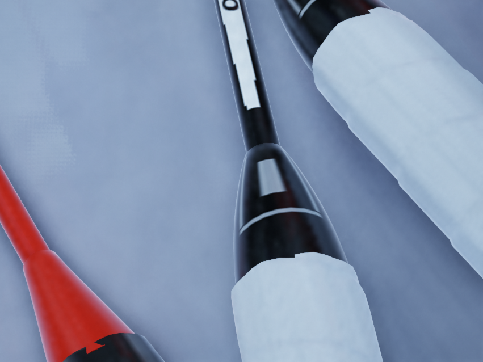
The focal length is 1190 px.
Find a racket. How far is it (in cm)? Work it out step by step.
Pixel: (420, 133)
Edges: (330, 103), (418, 26)
Apparent span = √((418 − 330)² + (103 − 26)²) = 117 px
Actual span ≈ 2.4 cm
Distance = focal length × actual span / apparent span = 1190 × 2.4 / 117 = 24.4 cm
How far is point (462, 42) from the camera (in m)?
0.300
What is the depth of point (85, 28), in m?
0.344
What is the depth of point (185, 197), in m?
0.291
